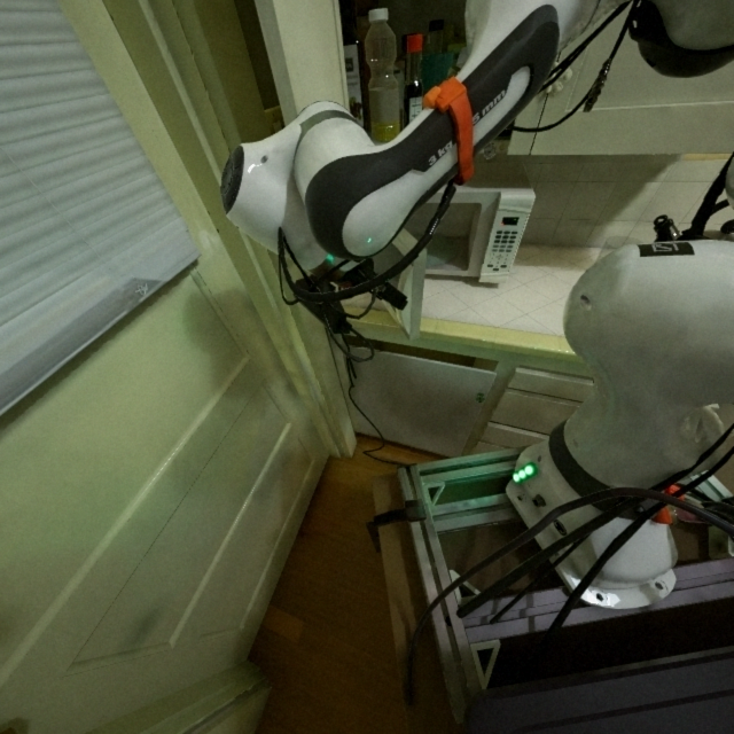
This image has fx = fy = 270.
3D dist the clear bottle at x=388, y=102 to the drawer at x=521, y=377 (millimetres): 788
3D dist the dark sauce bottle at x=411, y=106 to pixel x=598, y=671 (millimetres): 969
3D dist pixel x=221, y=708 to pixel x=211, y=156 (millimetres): 1315
